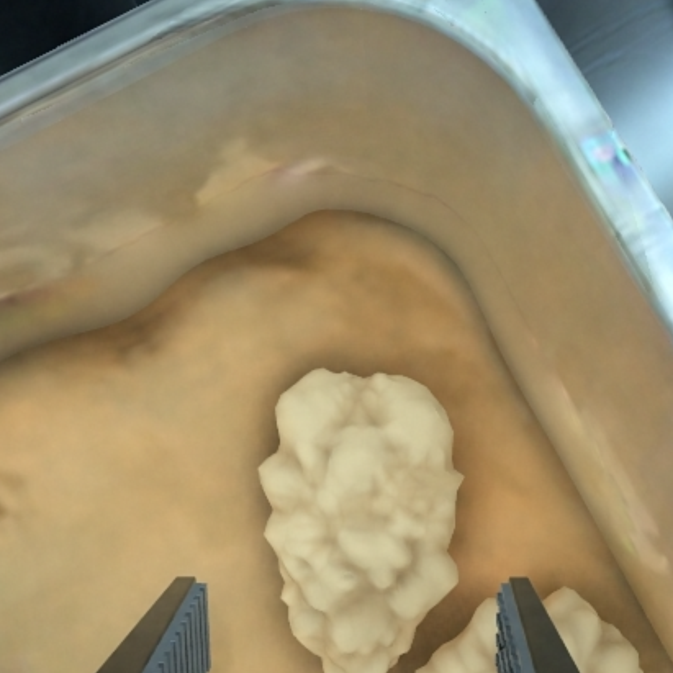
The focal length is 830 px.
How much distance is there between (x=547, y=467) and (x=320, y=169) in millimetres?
119

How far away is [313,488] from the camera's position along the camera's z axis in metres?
0.236

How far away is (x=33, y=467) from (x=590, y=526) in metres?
0.178

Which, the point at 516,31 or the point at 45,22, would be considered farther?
the point at 45,22

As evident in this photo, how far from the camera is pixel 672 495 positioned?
0.640 ft

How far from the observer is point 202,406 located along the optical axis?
0.262 meters

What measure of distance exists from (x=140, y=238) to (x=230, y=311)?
3.8 cm

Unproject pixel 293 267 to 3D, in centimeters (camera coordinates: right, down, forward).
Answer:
(-1.3, -2.2, 27.2)

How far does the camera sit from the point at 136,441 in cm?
26.4

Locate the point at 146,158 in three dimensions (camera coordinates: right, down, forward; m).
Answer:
(-0.045, -0.042, 0.204)

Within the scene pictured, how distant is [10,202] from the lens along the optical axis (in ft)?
0.640

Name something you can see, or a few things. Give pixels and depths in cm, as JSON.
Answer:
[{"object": "large steel pan", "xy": [647, 372], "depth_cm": 17.6}]

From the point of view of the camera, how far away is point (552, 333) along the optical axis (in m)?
0.219

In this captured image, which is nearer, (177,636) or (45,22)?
(177,636)

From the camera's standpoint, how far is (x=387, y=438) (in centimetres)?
23.5

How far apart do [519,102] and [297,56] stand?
53mm

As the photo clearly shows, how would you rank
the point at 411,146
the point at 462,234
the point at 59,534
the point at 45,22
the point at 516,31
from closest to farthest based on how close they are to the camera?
the point at 516,31 → the point at 411,146 → the point at 462,234 → the point at 59,534 → the point at 45,22

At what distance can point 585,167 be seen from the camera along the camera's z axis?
6.41 inches
